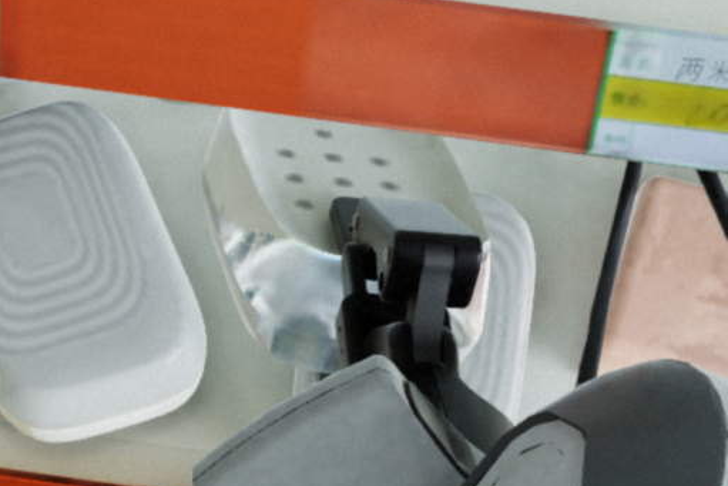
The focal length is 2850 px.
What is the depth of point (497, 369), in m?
1.08
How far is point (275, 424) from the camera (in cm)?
75.3
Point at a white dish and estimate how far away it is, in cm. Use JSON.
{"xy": [63, 280], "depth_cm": 109.8}
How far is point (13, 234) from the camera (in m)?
1.10
